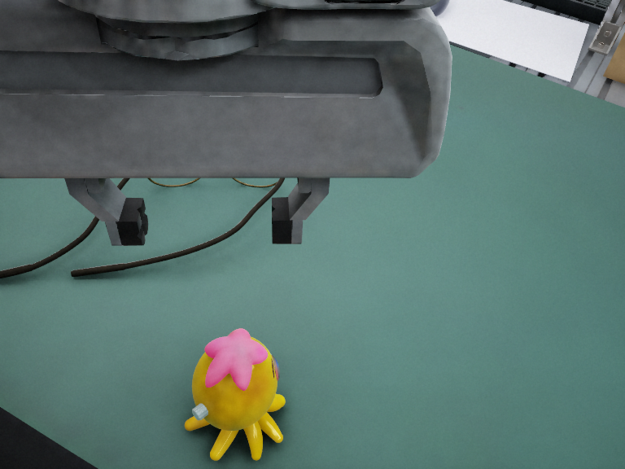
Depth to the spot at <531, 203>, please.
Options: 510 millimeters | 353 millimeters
510 millimeters
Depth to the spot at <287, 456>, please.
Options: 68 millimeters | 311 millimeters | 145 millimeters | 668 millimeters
311 millimeters
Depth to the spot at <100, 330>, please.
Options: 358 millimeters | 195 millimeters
358 millimeters
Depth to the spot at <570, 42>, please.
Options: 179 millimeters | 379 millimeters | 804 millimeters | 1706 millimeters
804 millimeters
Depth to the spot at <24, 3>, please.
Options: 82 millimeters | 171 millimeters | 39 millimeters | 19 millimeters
171 millimeters
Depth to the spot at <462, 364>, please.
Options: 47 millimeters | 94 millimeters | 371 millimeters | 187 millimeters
371 millimeters
